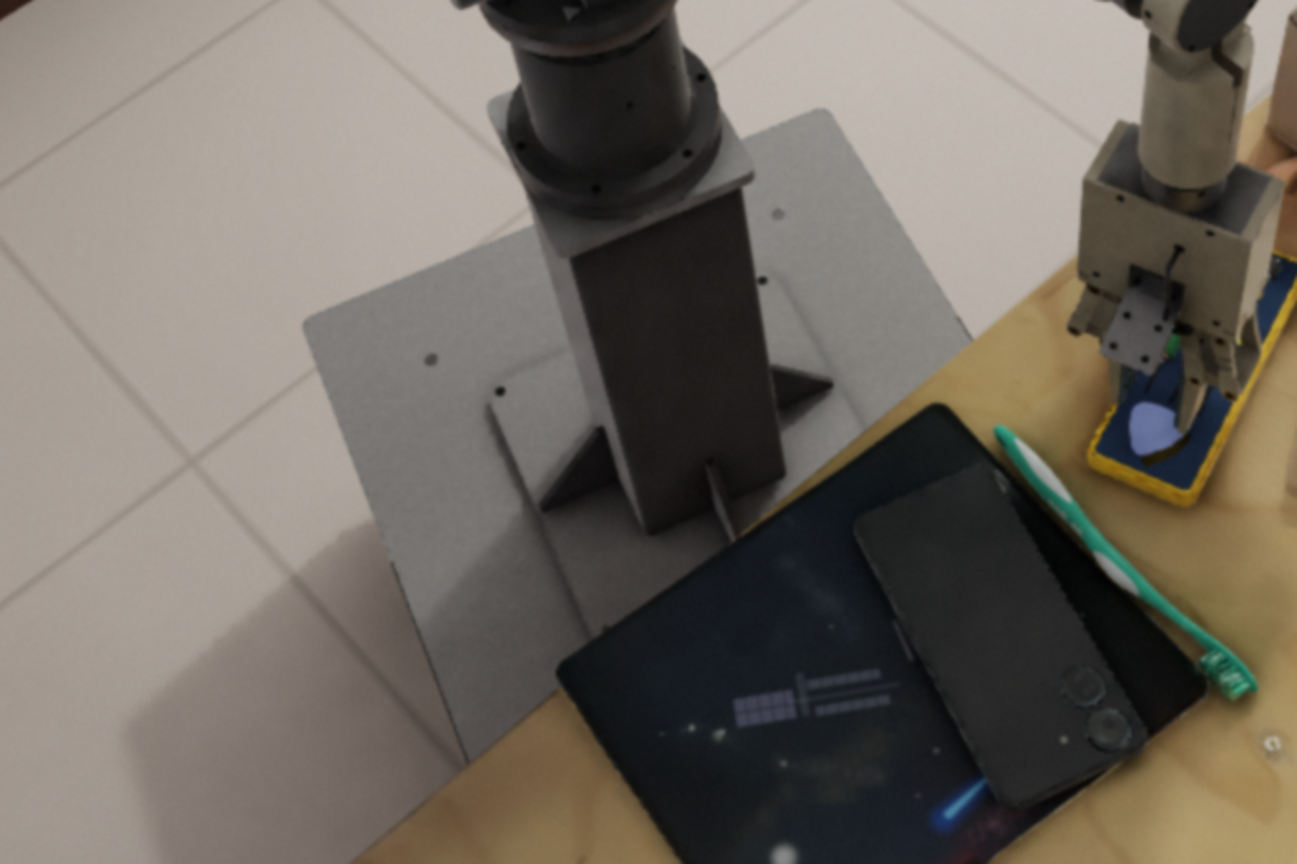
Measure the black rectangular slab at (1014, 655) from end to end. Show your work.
Real size ~ 17.0 cm
Edge pixels: (923, 487), (1079, 775)
Size in pixels = sqrt((1079 - 923)**2 + (775 - 487)**2) = 328 px
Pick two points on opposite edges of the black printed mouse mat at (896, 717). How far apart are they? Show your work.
Real size ~ 21.1 cm
Edge pixels: (751, 528), (1000, 853)
Size in pixels = sqrt((1000 - 751)**2 + (853 - 528)**2) = 409 px
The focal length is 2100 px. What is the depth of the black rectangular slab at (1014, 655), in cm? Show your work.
Distance = focal length * real size / size in pixels = 2100 * 17.0 / 328 = 108.8 cm
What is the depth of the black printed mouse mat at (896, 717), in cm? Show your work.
Distance = focal length * real size / size in pixels = 2100 * 21.1 / 409 = 108.3 cm
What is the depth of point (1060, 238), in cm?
211.9
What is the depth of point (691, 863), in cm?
100.6
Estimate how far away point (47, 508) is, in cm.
204.4
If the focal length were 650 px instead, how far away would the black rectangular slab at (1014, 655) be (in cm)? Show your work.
Distance = focal length * real size / size in pixels = 650 * 17.0 / 328 = 33.7 cm
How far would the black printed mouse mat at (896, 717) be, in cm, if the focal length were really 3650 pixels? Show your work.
Distance = focal length * real size / size in pixels = 3650 * 21.1 / 409 = 188.3 cm
